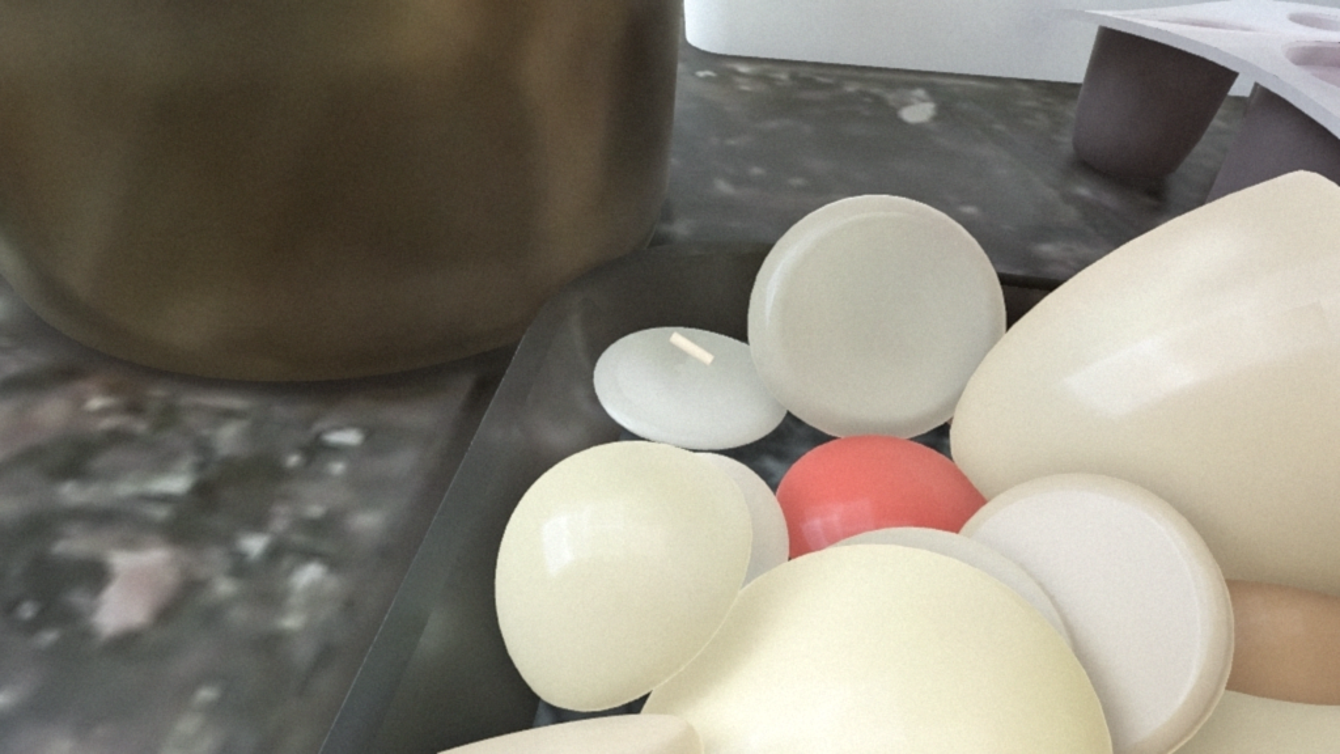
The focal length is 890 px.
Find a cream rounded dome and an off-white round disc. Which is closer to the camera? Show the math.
Cream rounded dome: pixel (639, 553), depth ≈ 9.8 cm
Off-white round disc: pixel (863, 358), depth ≈ 14.5 cm
Comparison: 9.8 < 14.5
Answer: cream rounded dome
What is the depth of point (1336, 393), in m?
0.100
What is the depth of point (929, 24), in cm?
30.8
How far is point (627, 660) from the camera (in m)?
0.097
